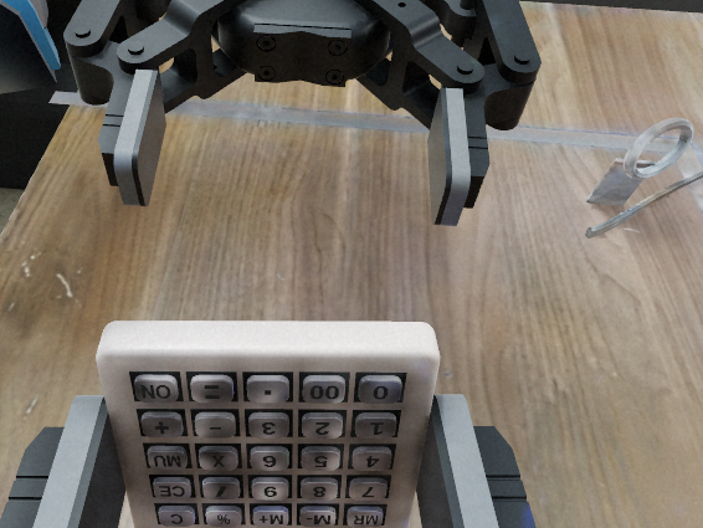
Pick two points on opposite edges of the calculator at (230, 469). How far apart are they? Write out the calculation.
Physical size: about 5.4 cm
Edge pixels: (122, 469), (419, 469)
Size in pixels = 419 - 122 = 297 px
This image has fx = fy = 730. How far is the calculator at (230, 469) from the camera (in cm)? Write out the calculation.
Depth = focal length * physical size / size in pixels = 730 * 5.4 / 297 = 13.3 cm
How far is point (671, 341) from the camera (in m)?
0.402
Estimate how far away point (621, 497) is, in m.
0.337
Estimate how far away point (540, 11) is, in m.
0.669
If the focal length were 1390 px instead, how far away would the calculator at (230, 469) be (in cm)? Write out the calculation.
Depth = focal length * physical size / size in pixels = 1390 * 5.4 / 297 = 25.3 cm
